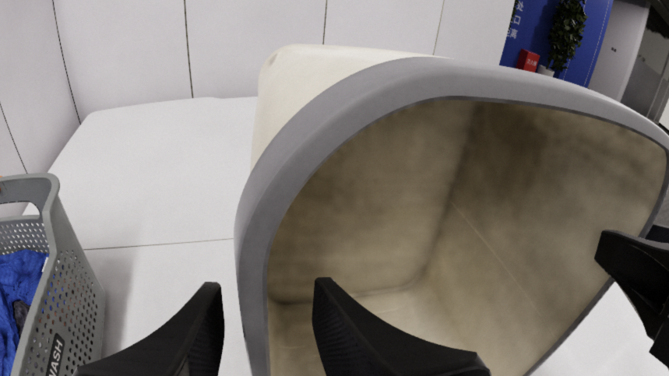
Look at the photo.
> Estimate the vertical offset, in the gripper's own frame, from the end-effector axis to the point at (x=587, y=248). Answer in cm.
1.2 centimetres down
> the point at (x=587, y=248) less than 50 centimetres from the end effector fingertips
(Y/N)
Y
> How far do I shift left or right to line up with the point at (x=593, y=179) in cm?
23.1 centimetres right
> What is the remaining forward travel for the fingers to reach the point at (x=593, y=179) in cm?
3.5 centimetres
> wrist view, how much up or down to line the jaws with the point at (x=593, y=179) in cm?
3.9 centimetres up
